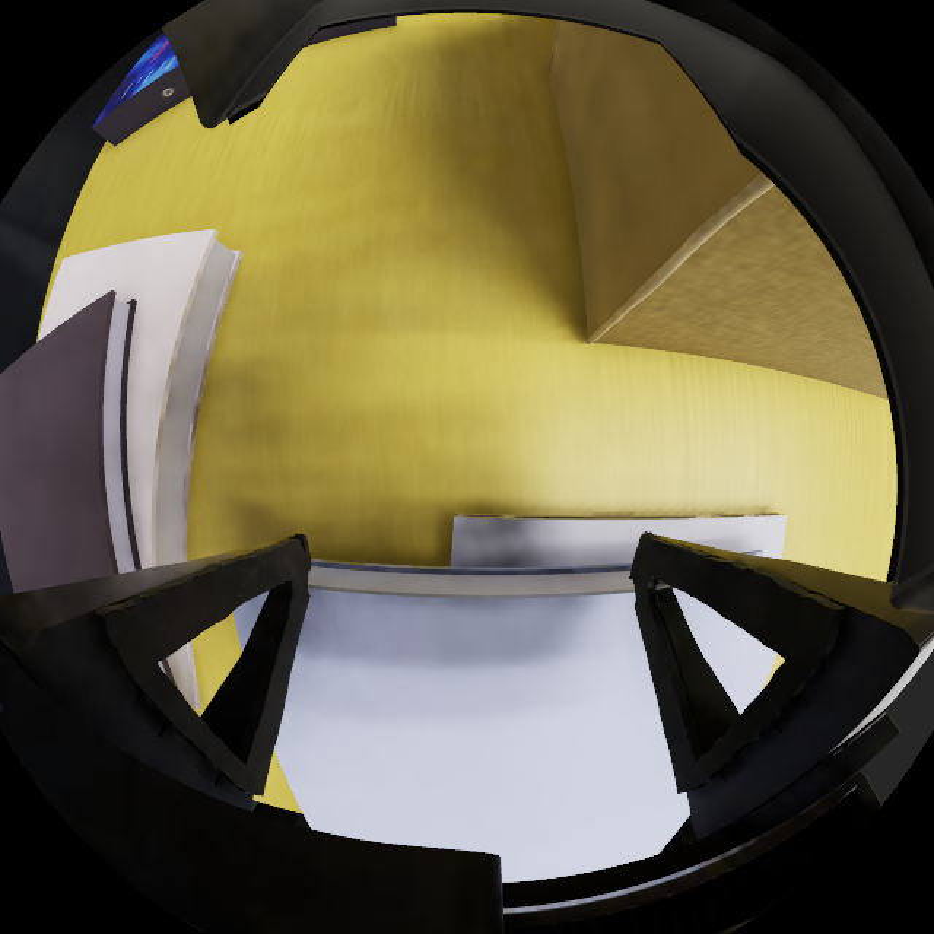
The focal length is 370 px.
How far ahead, along the approach direction, is pixel (853, 362) from the gripper fingers?
A. 55 millimetres
B. 15 millimetres
C. 29 millimetres
D. 8 millimetres
=> C.
Would a 20 millimetres advance of the TCP along its approach vector fall short of pixel (159, 402)?
A. No
B. Yes
=> B.
In a straight line, how far is pixel (149, 310) from the fingertips?
A. 279 millimetres
B. 174 millimetres
=> B.
which way to nudge the arm for pixel (159, 402), left or right
A. right
B. left
=> B.
Shift the hand to face pixel (853, 362): how much over and up or down?
A. right: 173 millimetres and down: 66 millimetres
B. left: 173 millimetres and up: 66 millimetres
C. right: 173 millimetres and up: 66 millimetres
D. left: 173 millimetres and down: 66 millimetres
=> C.
